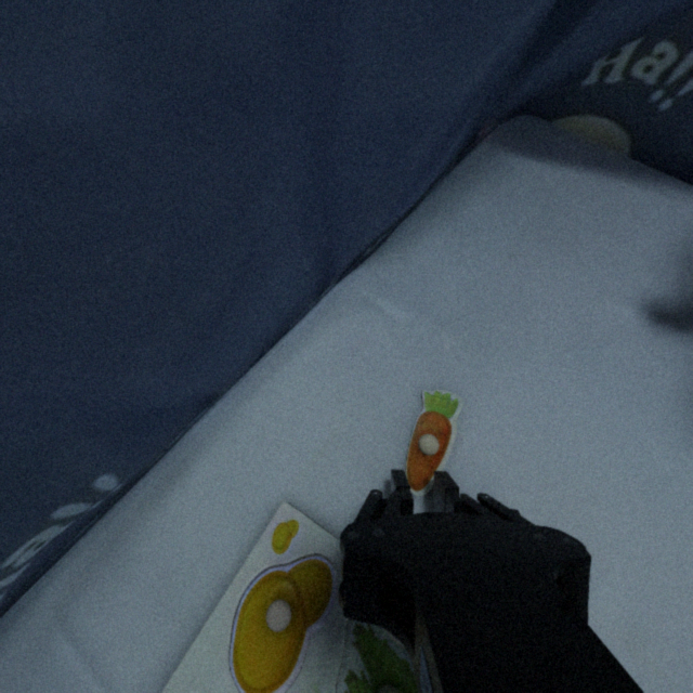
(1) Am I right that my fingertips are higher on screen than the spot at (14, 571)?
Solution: Yes.
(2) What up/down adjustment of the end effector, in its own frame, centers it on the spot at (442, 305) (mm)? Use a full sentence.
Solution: The gripper's vertical error to the spot at (442, 305), expressed in its own frame, is 112 mm up.
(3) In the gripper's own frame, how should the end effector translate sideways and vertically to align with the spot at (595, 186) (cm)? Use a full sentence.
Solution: Aligning the claw with the spot at (595, 186) in the end effector's frame takes 20.4 cm right and 23.5 cm up.
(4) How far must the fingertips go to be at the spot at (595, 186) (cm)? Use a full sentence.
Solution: The Euclidean distance from the gripper fingertips to the spot at (595, 186) is 34.1 cm.
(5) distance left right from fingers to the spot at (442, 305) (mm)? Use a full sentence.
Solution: Measured left/right from the fingertips, the spot at (442, 305) sits 36 mm right.
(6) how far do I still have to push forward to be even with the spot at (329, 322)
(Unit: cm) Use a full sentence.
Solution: In the gripper's forward direction, the gap from the tips to the spot at (329, 322) measures 7.2 cm.
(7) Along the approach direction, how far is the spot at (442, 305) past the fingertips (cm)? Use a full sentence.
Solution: The approach depth from the fingertips to the spot at (442, 305) is about 8.0 cm.
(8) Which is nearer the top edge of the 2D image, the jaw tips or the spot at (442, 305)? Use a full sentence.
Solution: The spot at (442, 305) is closer to the top edge than the jaw tips.
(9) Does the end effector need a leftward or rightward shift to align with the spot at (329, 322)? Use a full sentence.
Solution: Relative to the end effector, the spot at (329, 322) falls on the left.
